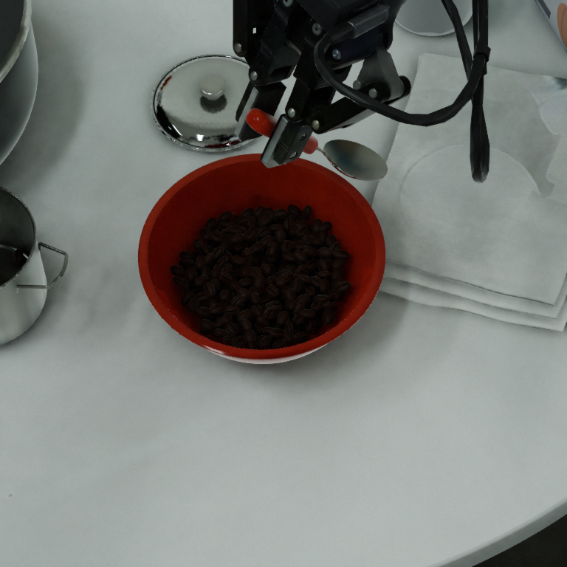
Input: How far from the camera would you say the red handled spoon at pixel [366, 164] is?
Output: 1064 mm from the camera.
Input: How far from the camera would you say the coffee bean at pixel [239, 341] is?
Output: 1057 mm from the camera.
Input: How far from the camera would you say pixel [184, 250] is?
Output: 1097 mm from the camera.
Input: How far from the camera would you say the coffee beans at pixel [285, 264] is?
Output: 1098 mm from the camera.
Input: How far from the camera would you say pixel [371, 225] is?
Output: 1071 mm from the camera.
Input: How far from the camera would you say pixel [0, 209] is?
Output: 1098 mm from the camera.
